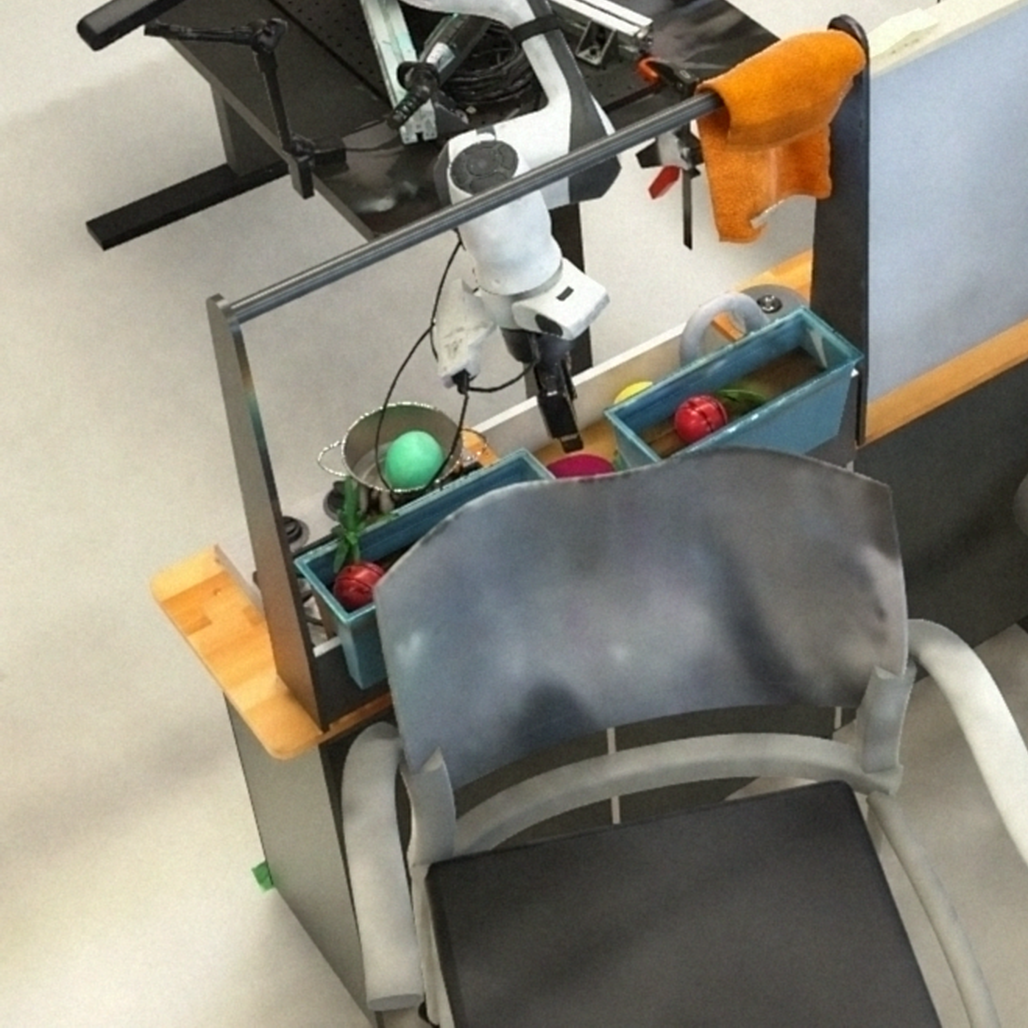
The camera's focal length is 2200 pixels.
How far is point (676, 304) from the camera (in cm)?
347.2
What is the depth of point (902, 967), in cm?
206.8
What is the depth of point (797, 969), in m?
2.072
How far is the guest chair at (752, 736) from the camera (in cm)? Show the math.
Physical size: about 61.2 cm
Edges: (358, 736), (1019, 736)
Size in the image = 1019 - 358 = 661 px
Distance = focal length * physical size / size in the image = 2200 * 61.2 / 661 = 203.7 cm
